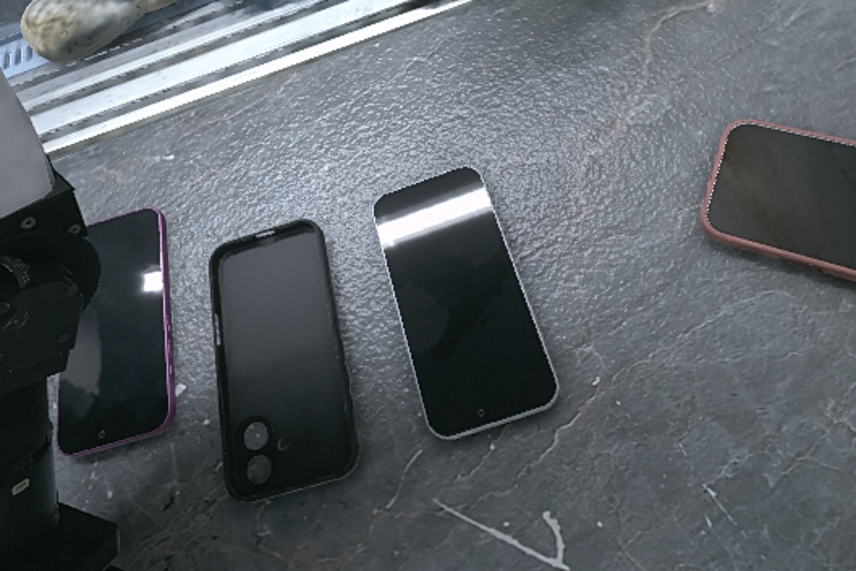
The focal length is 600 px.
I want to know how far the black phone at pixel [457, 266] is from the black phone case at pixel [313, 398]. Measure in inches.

4.3 inches

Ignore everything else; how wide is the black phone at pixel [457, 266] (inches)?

2.8 inches

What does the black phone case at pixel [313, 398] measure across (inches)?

3.0 inches

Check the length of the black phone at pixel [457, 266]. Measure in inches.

5.8 inches

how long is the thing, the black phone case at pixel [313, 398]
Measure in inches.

6.0 inches

